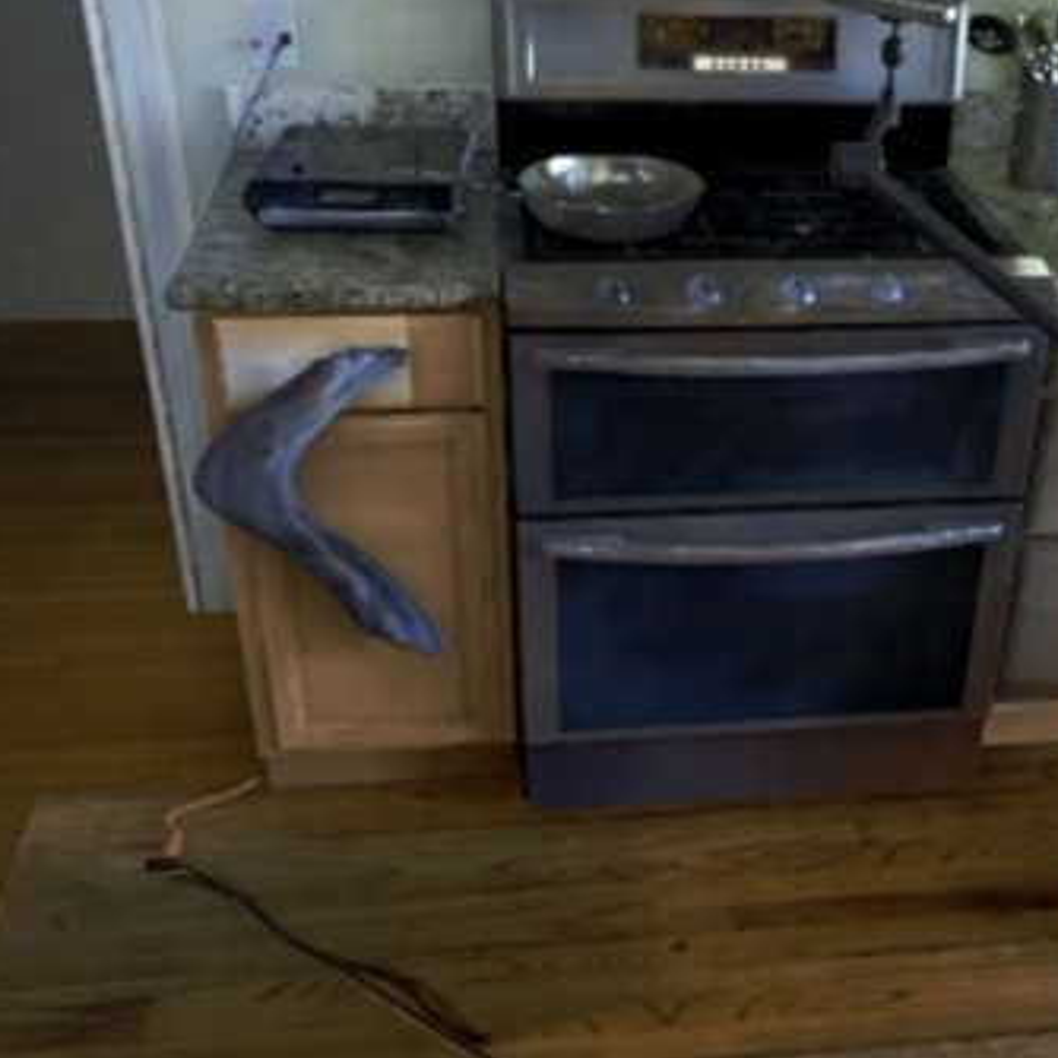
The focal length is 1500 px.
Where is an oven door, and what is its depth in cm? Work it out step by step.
Pixel: (844, 571)
Endpoints: (520, 629), (1006, 610)
Apparent size = sqrt((1006 - 520)^2 + (629 - 610)^2) = 486 px
True size ≈ 75.5 cm
Depth = focal length * true size / apparent size = 1500 * 75.5 / 486 = 233.0 cm
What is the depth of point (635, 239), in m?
2.100
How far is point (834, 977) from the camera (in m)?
2.197
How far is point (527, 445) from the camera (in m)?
2.089
